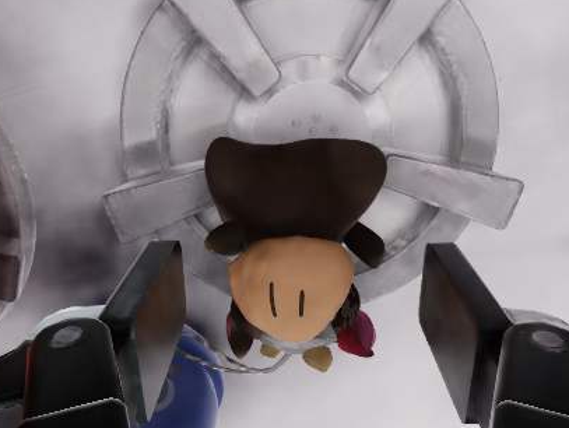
Checking: how far is point (537, 281) from my camera right now, in m? Answer in JSON.
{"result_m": 0.204}
Point (484, 220) is how far from point (408, 69), in m? Answer in JSON.
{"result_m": 0.057}
Tell me how far into the scene point (531, 151) sits, measured from the camera. (Unit: m) Answer in JSON.
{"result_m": 0.189}
